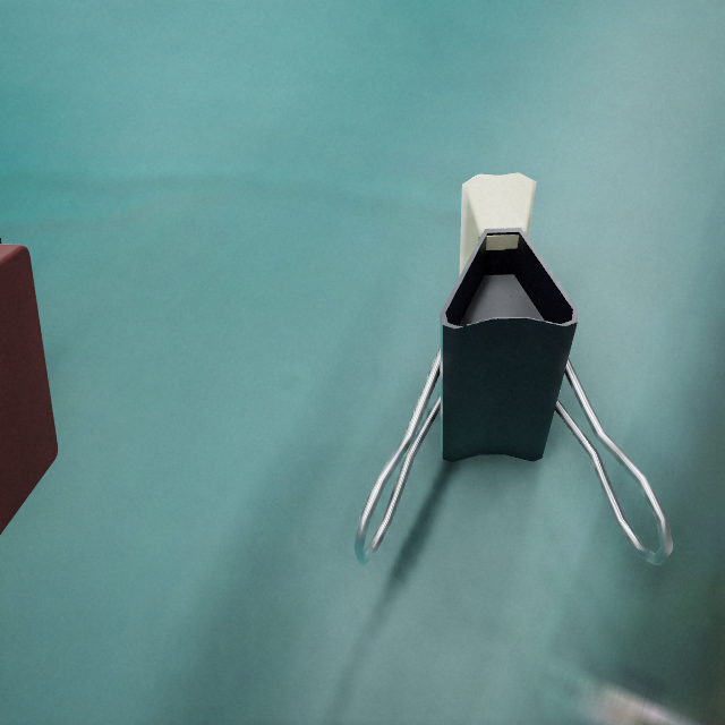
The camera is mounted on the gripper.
[request] Distance from the jaw tips to point (348, 47) along the approach axis?
Options: 8.5cm | 13.9cm
[reply] 13.9cm
[request] Which is closest to the pincers, the binder clip or point (295, 655)?
Options: the binder clip | point (295, 655)
[reply] the binder clip
[request] does the tool need to go right to center on point (348, 47)
Options: No | Yes
[reply] No
[request] From the fingertips, how far forward (along the gripper axis) is point (423, 221)?
Options: 9.3cm | 17.5cm
[reply] 9.3cm
[request] lateral delta fingertips to point (423, 221)
[reply] right by 0.5cm
